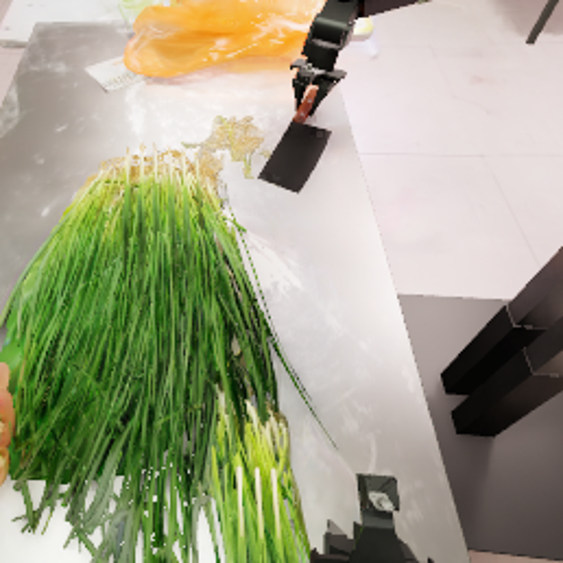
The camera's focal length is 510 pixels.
[INFO] the orange plastic bag located at (245, 9) camera depth: 1118 millimetres
[INFO] the cleaver located at (291, 151) camera distance: 1046 millimetres
[INFO] distance from camera to pixel (245, 27): 1149 millimetres
[INFO] pixel (241, 219)/pixel (557, 509) farther from lens: pixel (557, 509)
[INFO] pixel (238, 439) observed depth: 727 millimetres
[INFO] pixel (188, 402) camera distance: 713 millimetres
[INFO] pixel (149, 457) observed depth: 670 millimetres
[INFO] the cleaver located at (291, 151) to the orange plastic bag located at (245, 9) straight line: 380 millimetres
